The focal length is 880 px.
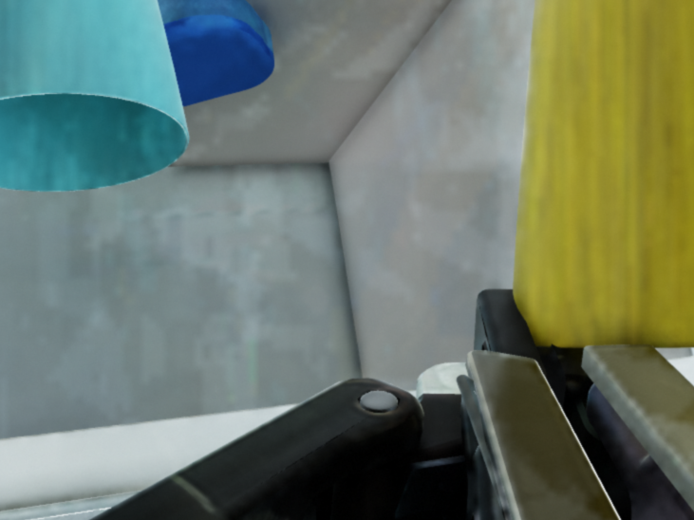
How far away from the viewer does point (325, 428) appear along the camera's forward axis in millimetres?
110

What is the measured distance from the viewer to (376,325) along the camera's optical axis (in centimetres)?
49.8

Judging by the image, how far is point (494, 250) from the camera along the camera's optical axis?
365mm

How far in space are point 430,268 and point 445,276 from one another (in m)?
0.017

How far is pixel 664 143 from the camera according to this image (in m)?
0.128

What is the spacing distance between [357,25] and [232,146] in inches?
5.58

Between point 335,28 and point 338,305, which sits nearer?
point 335,28

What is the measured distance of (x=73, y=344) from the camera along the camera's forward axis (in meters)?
0.481

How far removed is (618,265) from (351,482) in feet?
0.167

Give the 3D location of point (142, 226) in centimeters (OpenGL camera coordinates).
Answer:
(-11.9, 2.0, -51.1)

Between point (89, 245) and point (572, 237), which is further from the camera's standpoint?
point (89, 245)

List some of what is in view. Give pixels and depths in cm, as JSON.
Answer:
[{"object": "turquoise cup", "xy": [6, 76], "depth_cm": 23.6}]

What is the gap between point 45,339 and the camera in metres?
0.477

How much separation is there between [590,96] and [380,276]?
35.2cm

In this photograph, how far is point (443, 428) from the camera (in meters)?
0.122

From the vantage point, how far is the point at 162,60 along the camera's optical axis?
26.7 centimetres

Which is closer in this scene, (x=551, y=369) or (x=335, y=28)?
(x=551, y=369)

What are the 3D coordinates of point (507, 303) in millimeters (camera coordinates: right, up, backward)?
(28, -8, -155)
